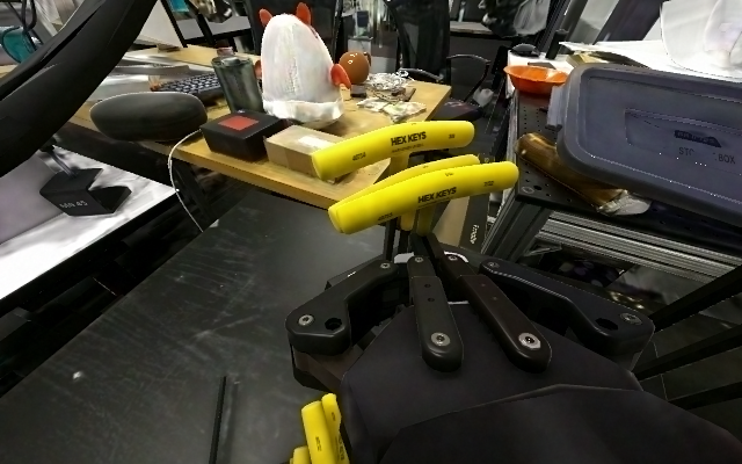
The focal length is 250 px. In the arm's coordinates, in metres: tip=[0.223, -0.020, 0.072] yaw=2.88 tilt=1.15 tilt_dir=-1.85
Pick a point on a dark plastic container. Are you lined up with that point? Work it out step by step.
Dark plastic container: pixel (620, 143)
Going straight down, the gripper lands at: (401, 321)
Offset right in the image: about 0.297 m
Offset up in the image: about 0.200 m
Image right, in the arm's axes = (cos(yaw), sin(yaw)) = (cos(2.88), sin(2.88)) = (-0.966, 0.259)
Image up, in the arm's axes = (-sin(yaw), cos(yaw)) = (-0.259, -0.966)
Move = offset right * image right + offset up * image up = 0.297 * (-0.966, 0.259) + 0.200 * (-0.259, -0.966) = (-0.339, -0.116) m
Goal = tip + move = (0.223, -0.020) + (-0.339, -0.116) = (-0.116, -0.136) m
Distance to move = sqrt((-0.339)^2 + (-0.116)^2) = 0.358 m
Lined up (within 0.02 m)? 0.358 >= 0.02, so no
